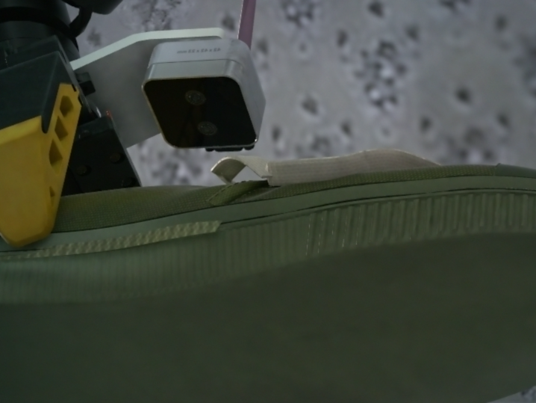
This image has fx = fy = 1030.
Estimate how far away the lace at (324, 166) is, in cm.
37.2
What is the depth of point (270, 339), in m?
0.35
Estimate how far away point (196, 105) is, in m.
0.42
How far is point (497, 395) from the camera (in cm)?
37.5
